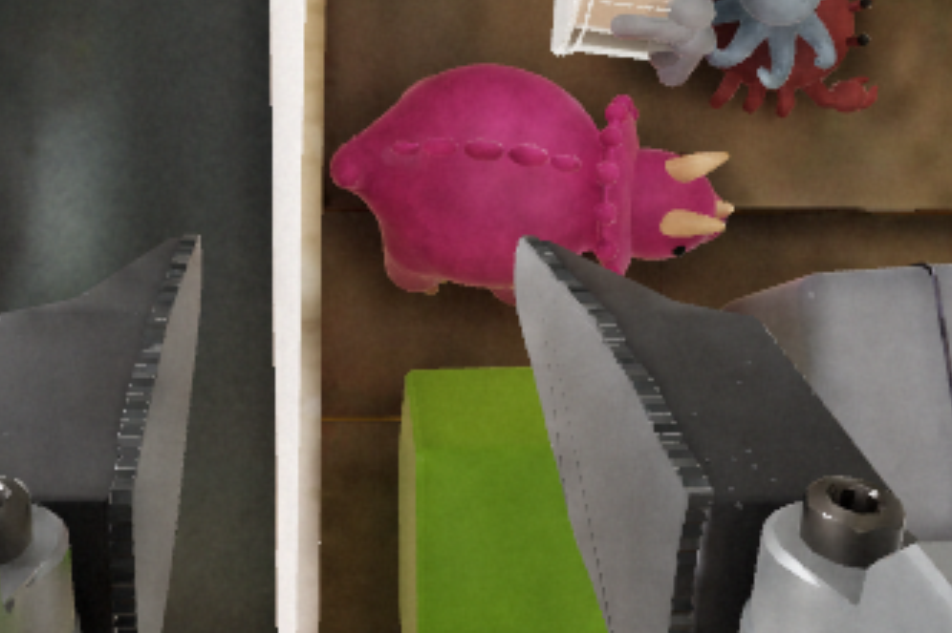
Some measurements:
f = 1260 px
Operator: Looking at the image, is the spot at (523, 600) situated on the gripper's left or right?
Robot: Right
Operator: How far to go forward till I'm level with the spot at (523, 600)? No need to be exact.
Robot: 2 cm
